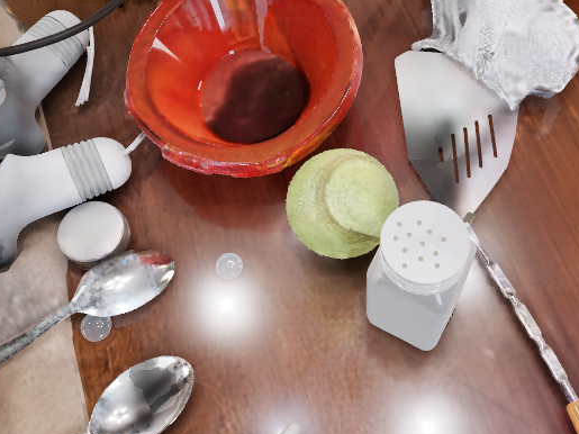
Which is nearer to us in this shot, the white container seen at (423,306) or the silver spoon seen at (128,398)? The white container
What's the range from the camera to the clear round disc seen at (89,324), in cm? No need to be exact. 42 centimetres
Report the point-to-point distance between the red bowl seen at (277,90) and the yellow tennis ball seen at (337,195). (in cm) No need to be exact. 12 centimetres
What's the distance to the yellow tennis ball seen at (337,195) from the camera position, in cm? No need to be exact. 37 centimetres
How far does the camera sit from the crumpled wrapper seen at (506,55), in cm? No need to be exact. 44 centimetres
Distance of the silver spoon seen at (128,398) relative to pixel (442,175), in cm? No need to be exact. 23 centimetres
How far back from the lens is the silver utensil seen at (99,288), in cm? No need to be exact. 41 centimetres
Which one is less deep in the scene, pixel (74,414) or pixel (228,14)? Pixel (74,414)
